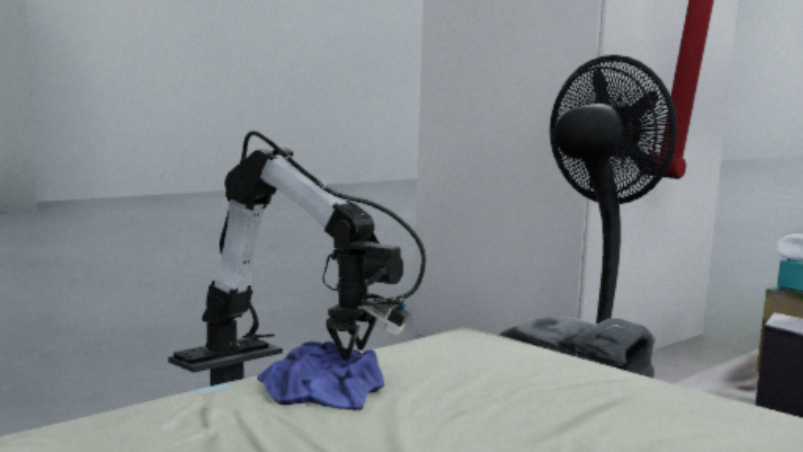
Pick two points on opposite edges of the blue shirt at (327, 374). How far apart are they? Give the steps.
Real size ≈ 23.3 cm
Endpoints: (265, 369), (383, 379)
Apparent size = √((383 - 265)² + (379 - 369)²) = 118 px
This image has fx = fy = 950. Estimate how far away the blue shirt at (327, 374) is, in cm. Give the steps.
Distance = focal length · real size / apparent size = 950 · 23.3 / 118 = 187.6 cm
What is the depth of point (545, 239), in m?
3.678
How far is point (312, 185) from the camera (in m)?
1.841
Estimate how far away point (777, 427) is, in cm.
179.9
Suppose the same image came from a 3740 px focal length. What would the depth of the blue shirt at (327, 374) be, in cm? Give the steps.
Distance = focal length · real size / apparent size = 3740 · 23.3 / 118 = 738.5 cm
